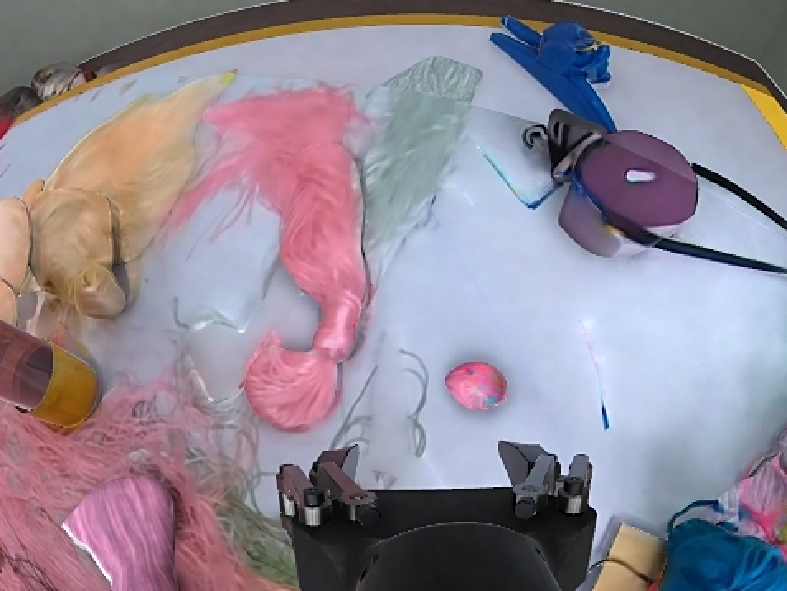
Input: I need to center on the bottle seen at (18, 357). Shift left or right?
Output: Left.
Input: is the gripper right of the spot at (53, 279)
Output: Yes.
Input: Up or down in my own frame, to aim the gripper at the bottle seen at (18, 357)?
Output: Up.
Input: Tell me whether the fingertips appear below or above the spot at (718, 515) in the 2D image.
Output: Above.
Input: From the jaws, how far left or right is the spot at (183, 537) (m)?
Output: 0.204 meters left.
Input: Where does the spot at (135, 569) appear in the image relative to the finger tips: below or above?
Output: Below.
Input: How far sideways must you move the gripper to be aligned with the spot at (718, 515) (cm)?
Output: 25.8 centimeters right.
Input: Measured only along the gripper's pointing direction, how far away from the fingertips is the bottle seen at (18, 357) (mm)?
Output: 26 millimeters.
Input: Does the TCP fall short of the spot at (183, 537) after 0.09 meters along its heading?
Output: No.
